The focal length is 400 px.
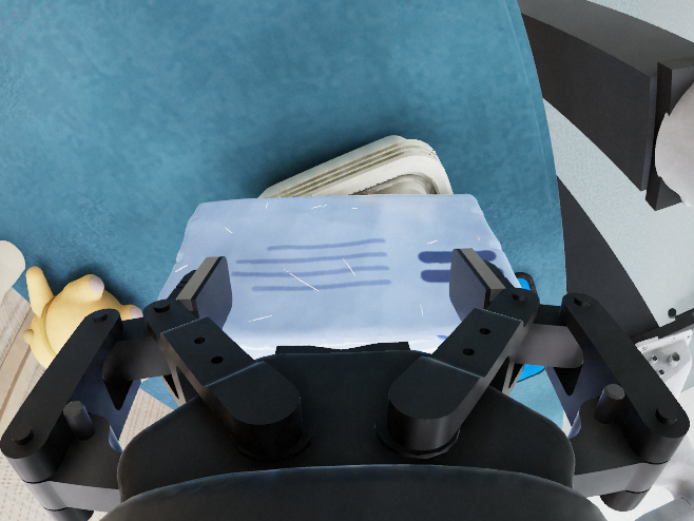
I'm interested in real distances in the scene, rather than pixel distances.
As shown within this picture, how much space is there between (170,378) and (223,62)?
0.26 metres

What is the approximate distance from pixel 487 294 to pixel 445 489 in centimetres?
9.3

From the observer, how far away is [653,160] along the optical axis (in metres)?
0.34

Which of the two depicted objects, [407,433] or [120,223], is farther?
[120,223]

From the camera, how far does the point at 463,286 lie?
13.5cm

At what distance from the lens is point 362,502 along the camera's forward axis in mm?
26

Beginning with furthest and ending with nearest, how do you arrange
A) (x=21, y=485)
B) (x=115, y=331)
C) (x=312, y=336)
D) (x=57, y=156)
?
(x=21, y=485) → (x=57, y=156) → (x=312, y=336) → (x=115, y=331)

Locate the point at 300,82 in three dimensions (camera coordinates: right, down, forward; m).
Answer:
(-0.036, -0.138, 0.290)

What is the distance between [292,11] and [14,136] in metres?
0.30

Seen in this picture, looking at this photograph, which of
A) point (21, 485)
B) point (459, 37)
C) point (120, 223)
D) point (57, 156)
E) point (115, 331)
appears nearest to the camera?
point (115, 331)

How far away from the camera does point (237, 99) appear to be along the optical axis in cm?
29.6

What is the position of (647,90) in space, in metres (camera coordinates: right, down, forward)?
(0.298, -0.163, 0.292)

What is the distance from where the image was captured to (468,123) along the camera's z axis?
318 millimetres

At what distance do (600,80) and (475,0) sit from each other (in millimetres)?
243

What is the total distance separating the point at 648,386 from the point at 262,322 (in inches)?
6.31

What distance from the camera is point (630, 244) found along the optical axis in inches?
55.75

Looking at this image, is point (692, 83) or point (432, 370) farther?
point (692, 83)

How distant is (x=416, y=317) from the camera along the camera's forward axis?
18.7cm

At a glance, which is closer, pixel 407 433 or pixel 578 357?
pixel 407 433

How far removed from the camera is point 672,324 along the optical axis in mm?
562

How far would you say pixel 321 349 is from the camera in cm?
9.1

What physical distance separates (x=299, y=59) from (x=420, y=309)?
0.683 ft

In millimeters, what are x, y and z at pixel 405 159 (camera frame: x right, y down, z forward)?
(39, -66, 254)
